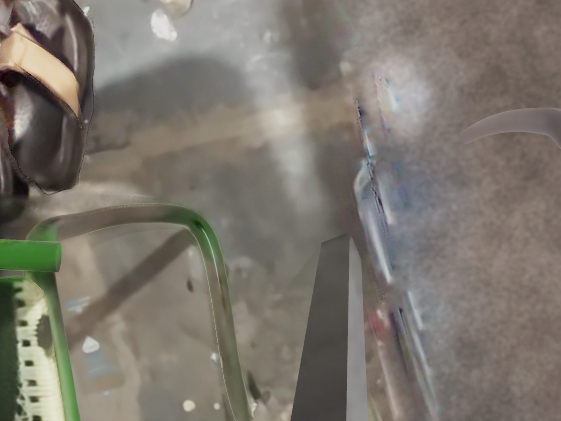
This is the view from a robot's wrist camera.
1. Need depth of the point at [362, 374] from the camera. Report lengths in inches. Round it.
26 inches.
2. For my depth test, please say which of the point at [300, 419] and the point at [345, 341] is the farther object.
The point at [345, 341].
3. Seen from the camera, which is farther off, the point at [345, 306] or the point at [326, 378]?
The point at [345, 306].
